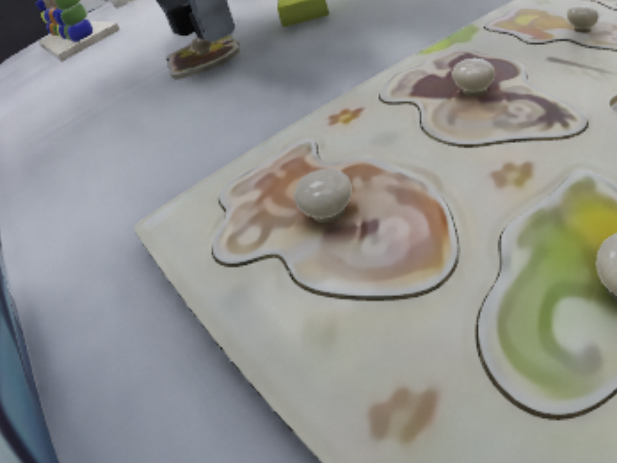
Determine the additional camera distance of point (249, 56) over the wooden animal peg puzzle board at (345, 396).
1. 162mm
2. 71mm
3. 107mm
Answer: 1
Determine the additional camera distance of point (296, 31) over point (189, 385).
1. 1180mm
2. 309mm
3. 604mm
4. 158mm
Answer: 4
Determine the additional camera distance of point (89, 394) over point (399, 403).
1. 48mm
2. 94mm
3. 25mm
Answer: 3
Is point (102, 278) less than 200mm out from the lens?
1. Yes
2. No
Answer: 1
Range to point (70, 102)?
1. 283mm
2. 1045mm
3. 543mm
Answer: 1
Between point (399, 403) and the wooden animal peg puzzle board at (345, 396), how far is it?
Answer: 9mm
